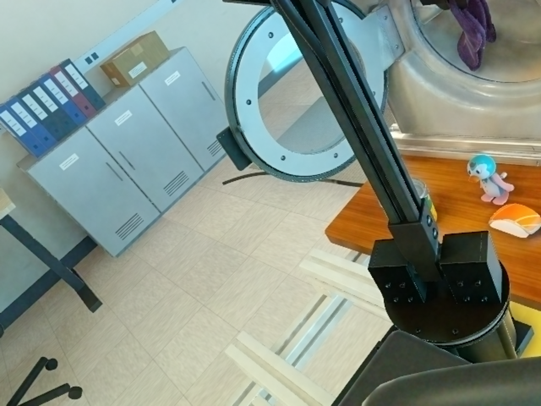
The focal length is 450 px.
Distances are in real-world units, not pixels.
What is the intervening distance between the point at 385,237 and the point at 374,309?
133 mm

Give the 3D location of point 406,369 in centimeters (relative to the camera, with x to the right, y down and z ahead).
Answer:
(3.5, 4.2, 11.5)

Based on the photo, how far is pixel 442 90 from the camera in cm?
64.2

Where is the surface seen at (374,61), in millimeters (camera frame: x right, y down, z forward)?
(145, -197, 626)

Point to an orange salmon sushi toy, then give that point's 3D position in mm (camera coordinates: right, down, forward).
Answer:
[517,217], at (287, 17, 522)

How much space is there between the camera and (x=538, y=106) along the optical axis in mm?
551

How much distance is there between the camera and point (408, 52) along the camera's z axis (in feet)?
2.13

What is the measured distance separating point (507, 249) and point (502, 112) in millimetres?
185

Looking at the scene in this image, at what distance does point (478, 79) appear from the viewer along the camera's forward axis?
623mm

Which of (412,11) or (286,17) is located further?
(412,11)

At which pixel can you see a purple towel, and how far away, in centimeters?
[467, 45], 60.9 centimeters

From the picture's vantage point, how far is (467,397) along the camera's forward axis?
0.251ft

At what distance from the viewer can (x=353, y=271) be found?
58.0cm

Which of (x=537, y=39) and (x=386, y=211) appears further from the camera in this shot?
(x=537, y=39)

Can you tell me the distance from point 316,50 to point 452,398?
19.9 centimetres

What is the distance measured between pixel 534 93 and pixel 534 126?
42mm

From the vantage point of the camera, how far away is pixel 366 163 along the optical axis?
0.947 ft

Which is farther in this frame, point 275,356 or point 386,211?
point 275,356

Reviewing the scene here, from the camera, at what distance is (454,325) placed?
1.121 feet
